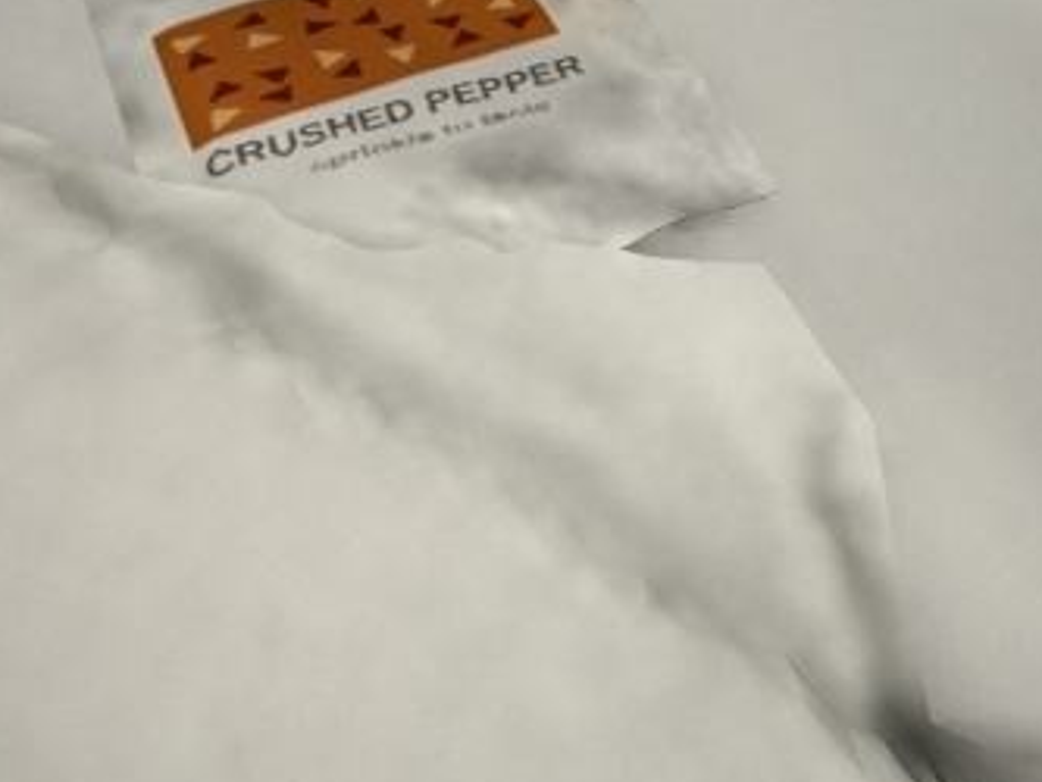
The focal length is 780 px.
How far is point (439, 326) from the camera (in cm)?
6.7
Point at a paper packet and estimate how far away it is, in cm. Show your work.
Position in the image: (492, 26)
Opposite edges: (138, 173), (663, 42)
Span in pixels = √((663 - 138)² + (173 - 42)²) = 541 px
True span ≈ 6.0 cm
Depth = focal length × true span / span in pixels = 780 × 6.0 / 541 = 8.7 cm
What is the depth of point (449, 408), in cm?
6.3
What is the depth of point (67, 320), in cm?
6.4
